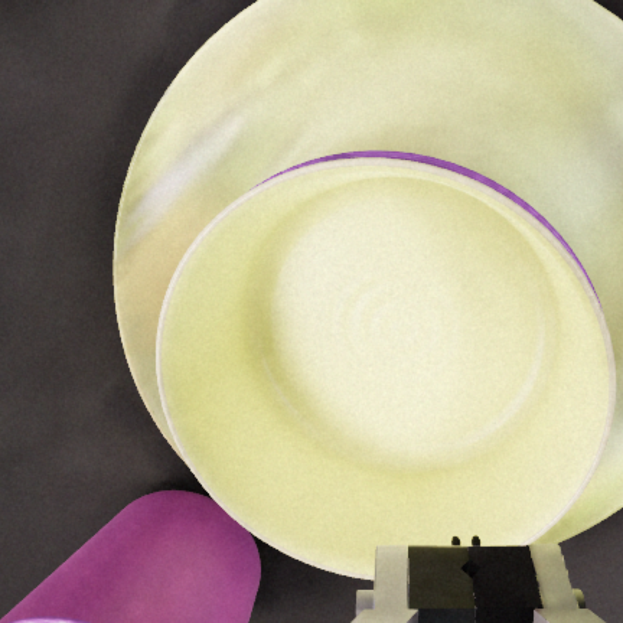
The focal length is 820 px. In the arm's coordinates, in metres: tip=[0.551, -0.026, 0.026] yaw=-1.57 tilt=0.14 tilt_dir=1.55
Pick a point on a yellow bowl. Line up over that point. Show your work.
Yellow bowl: pixel (356, 405)
Spot straight below the gripper: (489, 325)
Offset right in the picture ≈ -0.041 m
Offset up in the picture ≈ -0.030 m
Picture right, in the arm's axes = (cos(yaw), sin(yaw)) = (cos(-1.57), sin(-1.57)) = (0.001, -1.000)
Picture up, in the arm's axes = (-sin(yaw), cos(yaw)) = (1.000, 0.001)
Move = offset right · picture right + offset up · picture up = -0.041 · (0.001, -1.000) + (-0.030) · (1.000, 0.001) = (-0.030, 0.041) m
New position = tip + move = (0.551, -0.026) + (-0.030, 0.041) = (0.521, 0.015) m
Distance to move = √((-0.030)² + 0.041²) = 0.051 m
Lined up before the move (within 0.02 m)? 0.051 ≥ 0.02, so no
